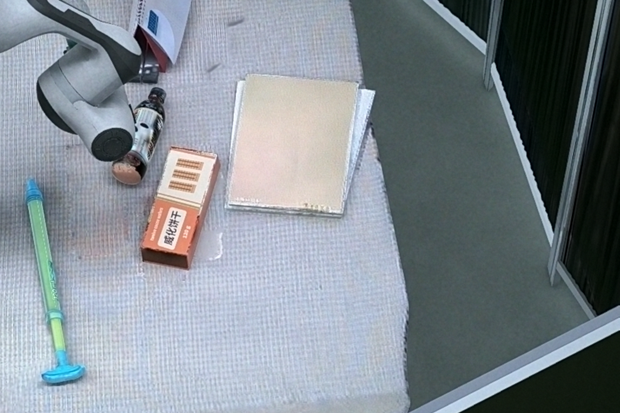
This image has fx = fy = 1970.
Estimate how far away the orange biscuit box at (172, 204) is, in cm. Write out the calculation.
True size ≈ 9.5 cm
Opposite edges: (154, 199), (206, 215)
Apparent size = √((206 - 154)² + (215 - 199)²) = 54 px
Depth = focal length · true size / apparent size = 1970 · 9.5 / 54 = 346.6 cm
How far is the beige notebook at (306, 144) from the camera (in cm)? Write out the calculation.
True size ≈ 20.6 cm
Opposite edges: (237, 136), (350, 150)
Apparent size = √((350 - 237)² + (150 - 136)²) = 114 px
Depth = focal length · true size / apparent size = 1970 · 20.6 / 114 = 356.0 cm
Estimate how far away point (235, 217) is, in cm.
347.9
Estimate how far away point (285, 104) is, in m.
3.590
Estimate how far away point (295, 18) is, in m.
3.723
